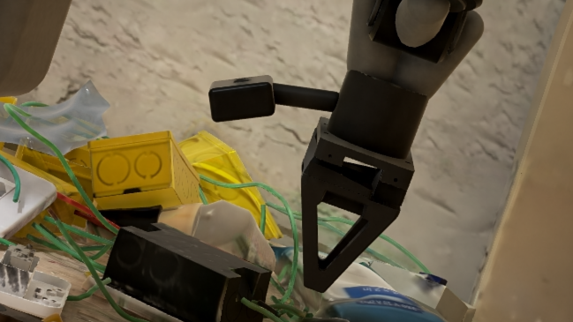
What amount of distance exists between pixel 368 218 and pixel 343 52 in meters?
0.608

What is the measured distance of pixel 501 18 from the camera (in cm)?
242.0

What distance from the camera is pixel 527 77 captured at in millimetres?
2428

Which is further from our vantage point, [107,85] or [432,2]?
[107,85]

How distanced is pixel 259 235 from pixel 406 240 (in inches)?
12.49

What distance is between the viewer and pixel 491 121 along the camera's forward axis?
2433mm

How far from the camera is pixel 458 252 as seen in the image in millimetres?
2450

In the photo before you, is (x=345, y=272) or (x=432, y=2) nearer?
(x=432, y=2)

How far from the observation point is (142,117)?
2.437 metres

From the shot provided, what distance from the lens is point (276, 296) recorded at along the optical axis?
2228mm

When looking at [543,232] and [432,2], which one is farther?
[543,232]

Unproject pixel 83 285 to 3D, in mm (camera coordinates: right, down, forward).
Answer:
(-145, 89, 2018)

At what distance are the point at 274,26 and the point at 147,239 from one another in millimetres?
464

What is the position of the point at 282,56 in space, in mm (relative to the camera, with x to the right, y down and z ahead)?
(-4, -90, 2428)

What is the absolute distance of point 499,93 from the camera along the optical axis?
2430mm

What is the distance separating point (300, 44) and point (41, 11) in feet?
3.017

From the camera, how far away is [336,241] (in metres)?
2.457
